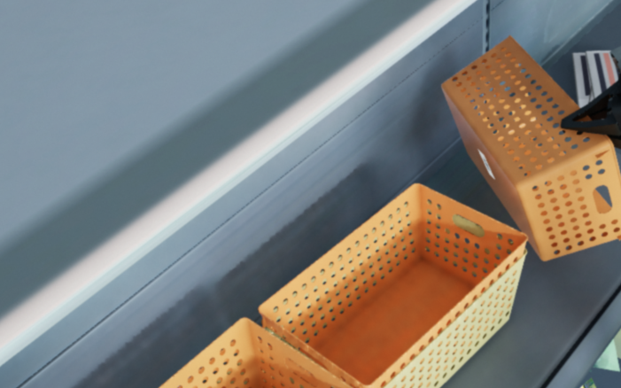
How far back from the lens is the orange basket seen at (515,194) in mm?
about 1014 mm
Depth comparison between the spot at (366,261) and the spot at (607,65): which is farther?
the spot at (607,65)
Checking: how far is the spot at (446,318) from my camera right now in mm?
about 895 mm
What distance is there between the spot at (366,261) and the spot at (446,318) in mm?
about 171 mm
I want to know how far the spot at (357,269) is from the camera. (Unit: mm)
about 1034 mm
